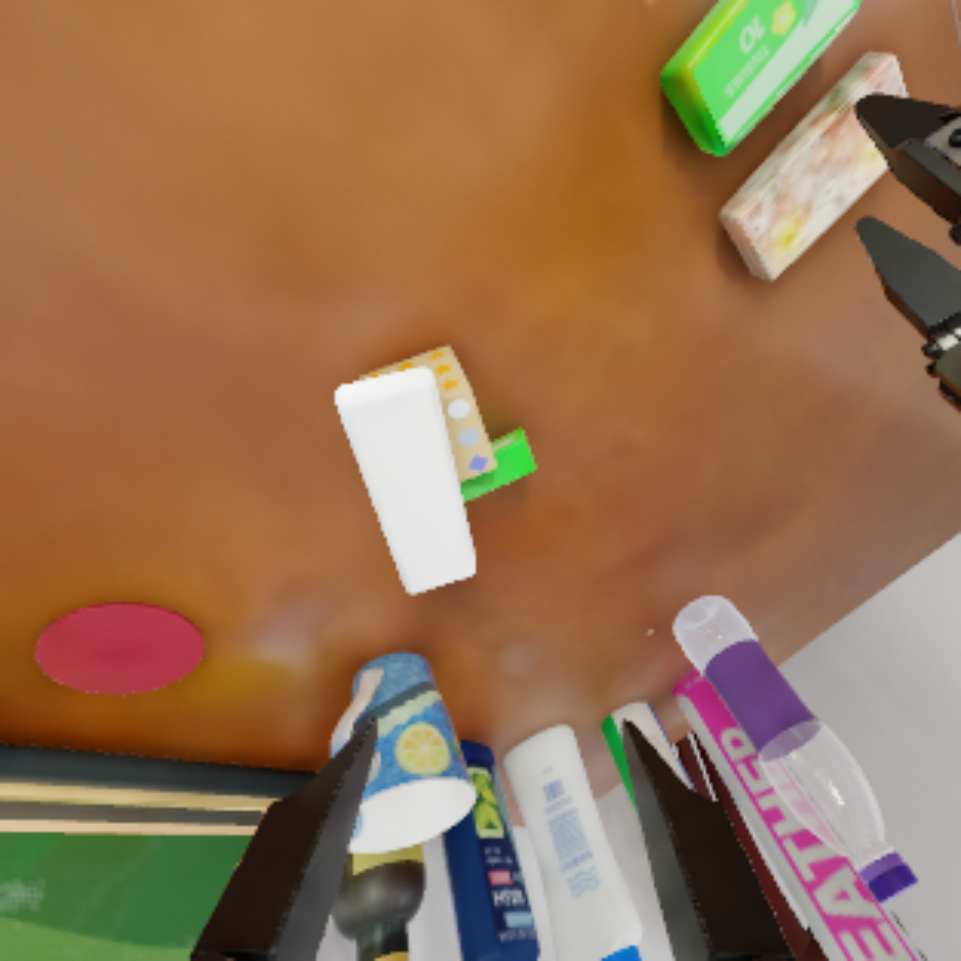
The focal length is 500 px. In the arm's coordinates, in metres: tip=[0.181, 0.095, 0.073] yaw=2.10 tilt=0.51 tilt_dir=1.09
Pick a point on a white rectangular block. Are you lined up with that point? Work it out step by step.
White rectangular block: at (403, 465)
Going straight down, the gripper lands at: (430, 467)
Gap right in the picture: about -0.011 m
Gap up in the picture: about 0.004 m
Picture right, in the arm's axes = (cos(yaw), sin(yaw)) = (cos(2.10), sin(2.10)) = (-0.505, 0.863)
Picture up, in the arm's axes = (-sin(yaw), cos(yaw)) = (-0.863, -0.505)
Move = gap right * picture right + gap up * picture up = -0.011 * (-0.505, 0.863) + 0.004 * (-0.863, -0.505) = (0.002, -0.012) m
Goal = tip + move = (0.181, 0.095) + (0.002, -0.012) = (0.183, 0.083) m
Distance to move = sqrt(0.002^2 + (-0.012)^2) = 0.012 m
Lined up (within 0.02 m)? 0.012 < 0.02, so yes
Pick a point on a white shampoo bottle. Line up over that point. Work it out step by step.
White shampoo bottle: at (603, 944)
Going straight down, the gripper lands at: (430, 467)
Gap right in the picture: about 0.087 m
Gap up in the picture: about -0.441 m
Picture right, in the arm's axes = (cos(yaw), sin(yaw)) = (cos(2.10), sin(2.10)) = (-0.505, 0.863)
Picture up, in the arm's axes = (-sin(yaw), cos(yaw)) = (-0.863, -0.505)
Move = gap right * picture right + gap up * picture up = 0.087 * (-0.505, 0.863) + (-0.441) * (-0.863, -0.505) = (0.337, 0.298) m
Goal = tip + move = (0.181, 0.095) + (0.337, 0.298) = (0.518, 0.393) m
Distance to move = sqrt(0.337^2 + 0.298^2) = 0.450 m
Lined up before moving (within 0.02 m)? 0.450 >= 0.02, so no
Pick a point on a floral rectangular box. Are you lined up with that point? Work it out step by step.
Floral rectangular box: at (766, 207)
Going straight down, the gripper lands at: (430, 467)
Gap right in the picture: about 0.196 m
Gap up in the picture: about 0.096 m
Picture right, in the arm's axes = (cos(yaw), sin(yaw)) = (cos(2.10), sin(2.10)) = (-0.505, 0.863)
Picture up, in the arm's axes = (-sin(yaw), cos(yaw)) = (-0.863, -0.505)
Move = gap right * picture right + gap up * picture up = 0.196 * (-0.505, 0.863) + 0.096 * (-0.863, -0.505) = (-0.182, 0.121) m
Goal = tip + move = (0.181, 0.095) + (-0.182, 0.121) = (-0.001, 0.216) m
Distance to move = sqrt((-0.182)^2 + 0.121^2) = 0.219 m
Lined up (within 0.02 m)? 0.219 >= 0.02, so no
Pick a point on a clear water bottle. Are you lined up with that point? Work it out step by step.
Clear water bottle: at (805, 750)
Going straight down, the gripper lands at: (430, 467)
Gap right in the picture: about 0.247 m
Gap up in the picture: about -0.264 m
Picture right, in the arm's axes = (cos(yaw), sin(yaw)) = (cos(2.10), sin(2.10)) = (-0.505, 0.863)
Picture up, in the arm's axes = (-sin(yaw), cos(yaw)) = (-0.863, -0.505)
Move = gap right * picture right + gap up * picture up = 0.247 * (-0.505, 0.863) + (-0.264) * (-0.863, -0.505) = (0.103, 0.346) m
Goal = tip + move = (0.181, 0.095) + (0.103, 0.346) = (0.284, 0.441) m
Distance to move = sqrt(0.103^2 + 0.346^2) = 0.361 m
Lined up (within 0.02 m)? 0.361 >= 0.02, so no
